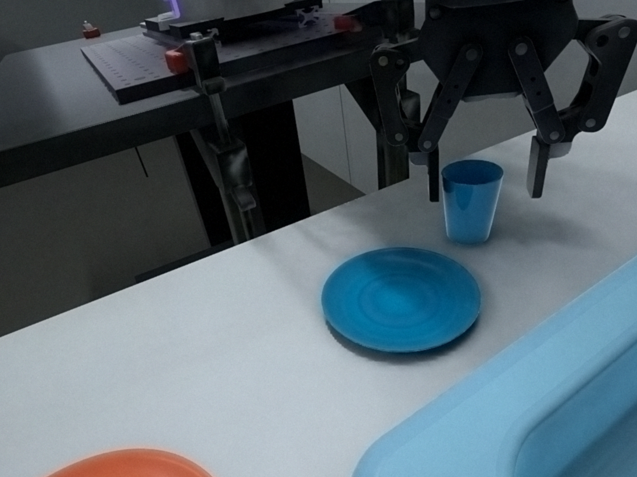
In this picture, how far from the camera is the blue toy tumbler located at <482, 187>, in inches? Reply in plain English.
The blue toy tumbler located at <482, 187> sits about 11.5 in away.
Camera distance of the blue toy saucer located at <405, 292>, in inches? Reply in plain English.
Roughly 11.2 in.
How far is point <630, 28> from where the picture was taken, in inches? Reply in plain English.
Approximately 9.0 in.
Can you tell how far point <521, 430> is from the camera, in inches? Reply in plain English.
I'd say 3.9 in.
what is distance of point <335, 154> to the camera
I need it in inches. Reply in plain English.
The camera is 75.5 in from point <335, 154>.
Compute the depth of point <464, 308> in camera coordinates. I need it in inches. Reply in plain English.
About 10.4 in from the camera.
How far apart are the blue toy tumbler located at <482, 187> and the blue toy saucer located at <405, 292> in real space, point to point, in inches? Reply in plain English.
I get 3.4 in.
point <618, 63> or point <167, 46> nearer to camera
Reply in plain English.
Point <618, 63> is in front.
